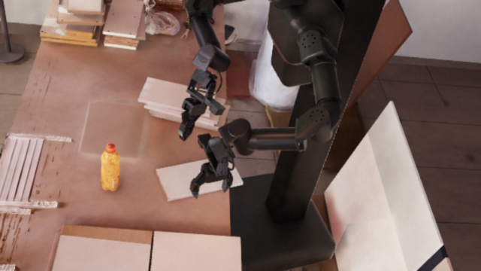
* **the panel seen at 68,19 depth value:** 2.61 meters
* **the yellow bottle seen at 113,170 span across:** 0.06 meters
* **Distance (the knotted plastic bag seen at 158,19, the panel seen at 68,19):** 0.44 meters
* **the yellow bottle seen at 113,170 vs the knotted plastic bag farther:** the knotted plastic bag
